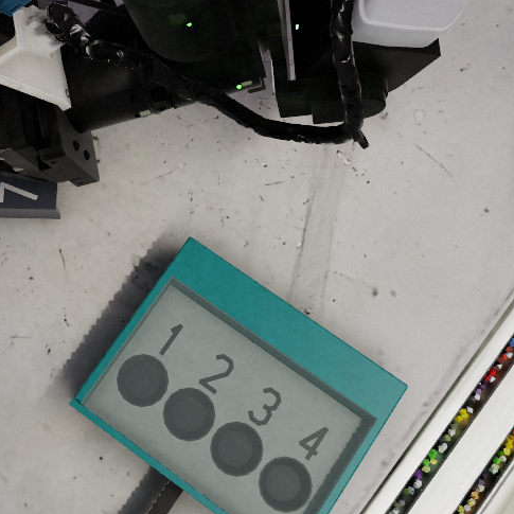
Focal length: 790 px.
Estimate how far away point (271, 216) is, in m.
0.500
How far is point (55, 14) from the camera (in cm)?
34.6
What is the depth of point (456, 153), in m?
0.508
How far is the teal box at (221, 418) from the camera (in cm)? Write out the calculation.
Actual size ≈ 14.5 cm
Edge pixels: (112, 343), (337, 498)
Apparent size = √((337 − 112)² + (498 − 343)²) = 273 px
Distance from the camera = focal length × actual size / apparent size = 790 × 14.5 / 273 = 42.0 cm
